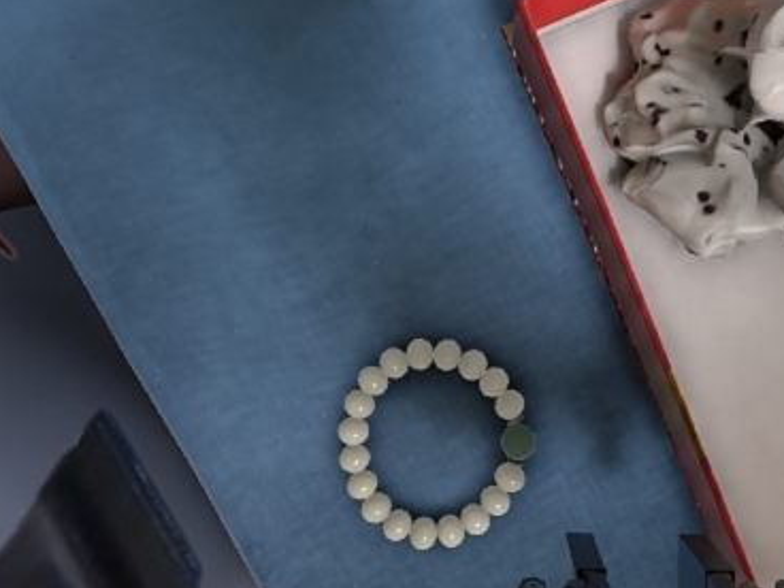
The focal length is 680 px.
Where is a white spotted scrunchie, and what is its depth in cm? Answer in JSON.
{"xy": [721, 137], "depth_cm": 19.2}
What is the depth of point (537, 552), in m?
0.231
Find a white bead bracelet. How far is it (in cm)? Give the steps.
Location: (361, 484)
Opposite edges: (369, 521), (491, 368)
Size in pixels = √((491 - 369)² + (521 - 368)²) = 196 px
Real size ≈ 6.4 cm
Distance from the camera = focal length · real size / size in pixels = 680 · 6.4 / 196 = 22.2 cm
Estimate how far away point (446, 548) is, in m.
0.231
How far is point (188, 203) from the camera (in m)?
0.230
